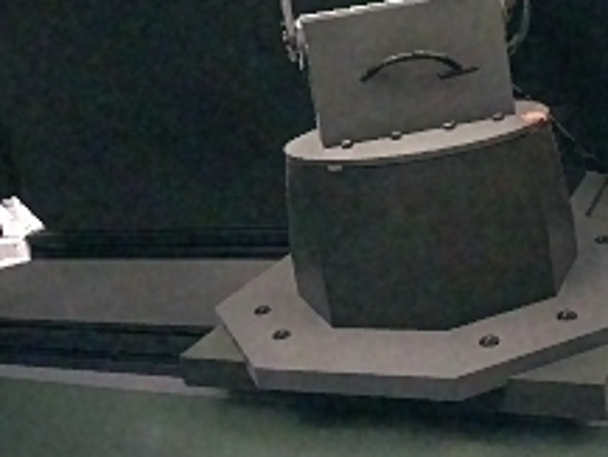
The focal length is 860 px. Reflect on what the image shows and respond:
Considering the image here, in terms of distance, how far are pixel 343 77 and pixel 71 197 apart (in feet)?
1.317

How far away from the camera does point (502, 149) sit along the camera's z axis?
1.129 feet

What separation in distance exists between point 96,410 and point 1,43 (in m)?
0.385

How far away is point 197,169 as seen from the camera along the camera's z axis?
680 millimetres

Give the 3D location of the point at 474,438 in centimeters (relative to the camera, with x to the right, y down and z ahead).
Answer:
(6.7, 8.1, 33.7)

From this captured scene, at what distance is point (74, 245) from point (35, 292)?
77 millimetres

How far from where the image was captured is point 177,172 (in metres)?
0.686

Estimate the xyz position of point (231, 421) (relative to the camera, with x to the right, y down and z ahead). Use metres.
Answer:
(-0.031, 0.084, 0.386)

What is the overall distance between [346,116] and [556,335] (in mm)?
129

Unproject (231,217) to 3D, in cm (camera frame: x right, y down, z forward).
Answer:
(-5.7, -1.0, 68.6)

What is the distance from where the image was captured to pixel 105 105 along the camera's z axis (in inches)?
26.34

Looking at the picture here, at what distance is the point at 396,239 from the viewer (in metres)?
0.348

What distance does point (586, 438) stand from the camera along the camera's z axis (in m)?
0.323

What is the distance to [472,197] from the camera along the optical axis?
342 mm

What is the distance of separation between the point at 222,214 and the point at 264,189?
0.154ft

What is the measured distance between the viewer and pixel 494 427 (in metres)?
0.342

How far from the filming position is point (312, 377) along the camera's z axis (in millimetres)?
340
